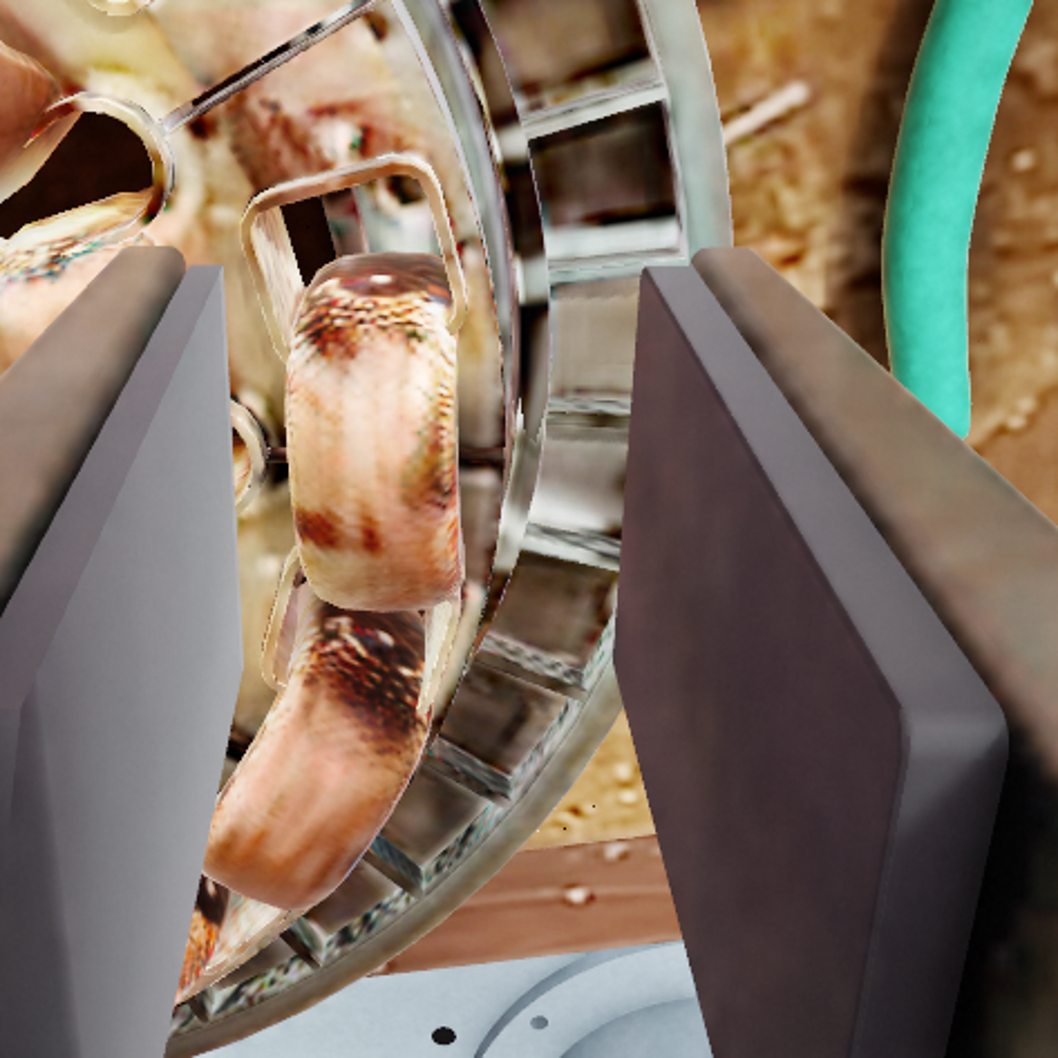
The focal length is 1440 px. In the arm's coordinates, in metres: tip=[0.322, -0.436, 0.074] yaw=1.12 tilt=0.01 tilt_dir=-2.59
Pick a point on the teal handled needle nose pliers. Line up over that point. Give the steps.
Teal handled needle nose pliers: pixel (947, 177)
Spot straight below the gripper: (433, 403)
Offset right in the picture: about 0.056 m
Offset up in the picture: about 0.005 m
Picture right, in the arm's axes = (cos(yaw), sin(yaw)) = (cos(1.12), sin(1.12)) = (0.436, 0.900)
Picture up, in the arm's axes = (-sin(yaw), cos(yaw)) = (-0.900, 0.436)
Move = offset right * picture right + offset up * picture up = 0.056 * (0.436, 0.900) + 0.005 * (-0.900, 0.436) = (0.020, 0.053) m
Target = tip + move = (0.322, -0.436) + (0.020, 0.053) = (0.342, -0.383) m
Distance to move = sqrt(0.020^2 + 0.053^2) = 0.057 m
Lined up before the move (within 0.02 m)? 0.057 >= 0.02, so no
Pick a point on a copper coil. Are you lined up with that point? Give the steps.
Copper coil: pixel (354, 343)
Spot straight below the gripper: (433, 403)
Offset right in the picture: about -0.005 m
Offset up in the picture: about 0.004 m
Picture right, in the arm's axes = (cos(yaw), sin(yaw)) = (cos(1.12), sin(1.12)) = (0.436, 0.900)
Picture up, in the arm's axes = (-sin(yaw), cos(yaw)) = (-0.900, 0.436)
Move = offset right * picture right + offset up * picture up = -0.005 * (0.436, 0.900) + 0.004 * (-0.900, 0.436) = (-0.006, -0.003) m
Target = tip + move = (0.322, -0.436) + (-0.006, -0.003) = (0.316, -0.439) m
Distance to move = sqrt((-0.006)^2 + (-0.003)^2) = 0.007 m
Lined up (within 0.02 m)? 0.007 < 0.02, so yes
